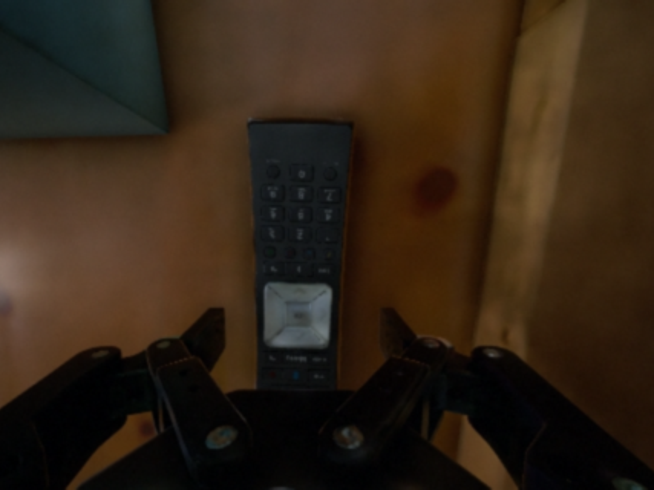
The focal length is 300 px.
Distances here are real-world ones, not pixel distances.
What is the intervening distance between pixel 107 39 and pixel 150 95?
29 mm

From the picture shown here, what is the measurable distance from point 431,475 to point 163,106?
0.183 meters

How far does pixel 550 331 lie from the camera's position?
0.125 metres

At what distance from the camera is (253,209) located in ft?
0.458

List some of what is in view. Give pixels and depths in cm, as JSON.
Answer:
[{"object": "black remote", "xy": [319, 164], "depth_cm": 13.6}]

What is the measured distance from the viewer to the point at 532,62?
14.1 centimetres

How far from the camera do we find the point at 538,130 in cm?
13.6

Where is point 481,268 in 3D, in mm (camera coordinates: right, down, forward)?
(90, 14, 179)

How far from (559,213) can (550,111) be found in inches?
1.76

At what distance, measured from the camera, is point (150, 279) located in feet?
0.565

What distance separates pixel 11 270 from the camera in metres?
0.168

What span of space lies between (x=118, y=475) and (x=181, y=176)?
0.141 m

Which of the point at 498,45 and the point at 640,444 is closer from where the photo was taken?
the point at 640,444

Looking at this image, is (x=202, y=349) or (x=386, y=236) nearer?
(x=202, y=349)

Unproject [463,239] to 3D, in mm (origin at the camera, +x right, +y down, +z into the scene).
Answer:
(78, -3, 175)

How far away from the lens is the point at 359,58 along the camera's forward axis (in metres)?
0.155

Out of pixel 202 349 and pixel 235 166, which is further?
pixel 235 166

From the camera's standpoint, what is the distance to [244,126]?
0.520 ft
